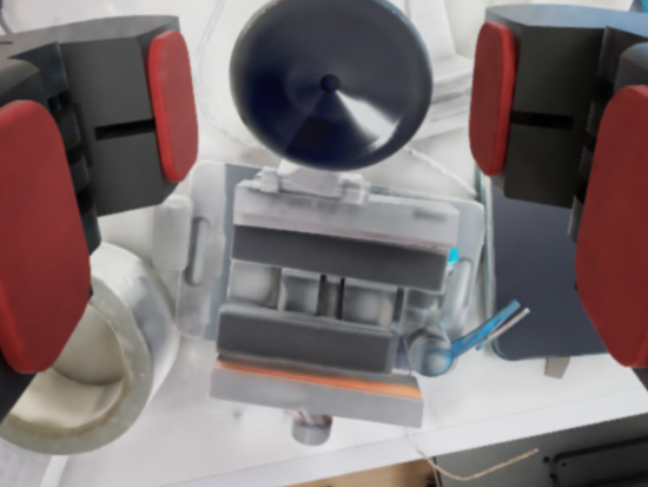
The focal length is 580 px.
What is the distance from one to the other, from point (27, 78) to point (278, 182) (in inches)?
5.64

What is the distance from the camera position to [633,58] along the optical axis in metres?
0.080

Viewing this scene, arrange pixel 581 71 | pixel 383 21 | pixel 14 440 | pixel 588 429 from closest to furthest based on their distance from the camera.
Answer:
pixel 581 71, pixel 383 21, pixel 14 440, pixel 588 429

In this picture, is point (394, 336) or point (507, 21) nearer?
point (507, 21)

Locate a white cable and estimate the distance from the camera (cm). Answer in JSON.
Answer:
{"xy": [197, 81], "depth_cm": 27.5}

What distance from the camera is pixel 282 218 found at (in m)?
0.256

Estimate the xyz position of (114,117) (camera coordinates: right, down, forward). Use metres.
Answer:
(-0.045, -0.027, 0.125)

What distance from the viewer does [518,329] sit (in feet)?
1.054

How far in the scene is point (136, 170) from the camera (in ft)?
0.431

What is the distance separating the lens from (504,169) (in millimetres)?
133

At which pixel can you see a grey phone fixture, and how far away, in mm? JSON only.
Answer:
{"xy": [322, 295], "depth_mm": 289}

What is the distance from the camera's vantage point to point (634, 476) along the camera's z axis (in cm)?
87.6

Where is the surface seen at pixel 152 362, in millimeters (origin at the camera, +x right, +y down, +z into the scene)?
(-86, 60, 290)

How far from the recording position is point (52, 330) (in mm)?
81

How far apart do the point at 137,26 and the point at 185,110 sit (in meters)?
0.022

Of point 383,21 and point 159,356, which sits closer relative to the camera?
point 383,21

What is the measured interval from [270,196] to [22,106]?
0.587 ft

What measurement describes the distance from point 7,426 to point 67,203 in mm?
264

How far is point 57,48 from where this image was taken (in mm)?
105
